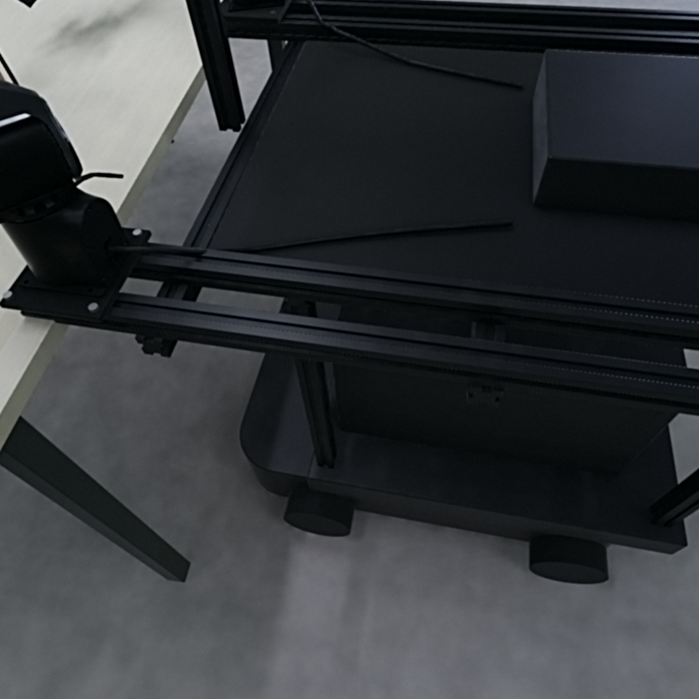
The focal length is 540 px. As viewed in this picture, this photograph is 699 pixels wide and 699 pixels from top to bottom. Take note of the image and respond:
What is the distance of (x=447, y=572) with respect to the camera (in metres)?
1.121

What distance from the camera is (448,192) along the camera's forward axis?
65.0 cm

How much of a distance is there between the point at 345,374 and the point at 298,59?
0.503 meters

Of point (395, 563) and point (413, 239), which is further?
point (395, 563)

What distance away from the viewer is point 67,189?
48.3 centimetres

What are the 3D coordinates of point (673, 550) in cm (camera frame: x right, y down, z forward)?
(54.2, 33.4, 92.0)

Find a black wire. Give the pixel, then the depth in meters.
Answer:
[352,37], 0.824 meters

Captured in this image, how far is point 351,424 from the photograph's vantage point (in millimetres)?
996

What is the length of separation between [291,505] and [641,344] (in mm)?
694

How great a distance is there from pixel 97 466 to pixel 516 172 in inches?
44.05

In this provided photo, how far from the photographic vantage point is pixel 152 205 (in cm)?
178.5

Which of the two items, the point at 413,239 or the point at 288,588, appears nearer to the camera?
the point at 413,239

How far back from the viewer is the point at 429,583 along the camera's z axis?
1.109 m

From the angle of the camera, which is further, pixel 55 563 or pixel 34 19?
pixel 55 563

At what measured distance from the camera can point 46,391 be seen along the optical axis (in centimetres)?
139.7

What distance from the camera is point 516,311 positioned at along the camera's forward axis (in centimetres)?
52.2

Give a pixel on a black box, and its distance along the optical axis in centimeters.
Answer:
(606, 117), 60.6 centimeters

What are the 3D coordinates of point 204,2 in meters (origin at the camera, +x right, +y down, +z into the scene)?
(-0.166, -0.398, 0.606)

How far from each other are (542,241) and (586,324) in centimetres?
12.1
